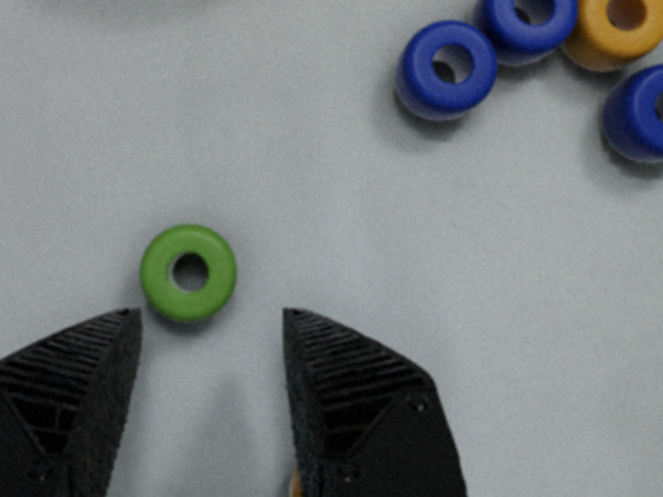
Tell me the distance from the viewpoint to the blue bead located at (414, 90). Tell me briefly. Around 224mm.
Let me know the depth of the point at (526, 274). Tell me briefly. 245mm.
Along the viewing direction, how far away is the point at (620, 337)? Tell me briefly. Maybe 248mm.
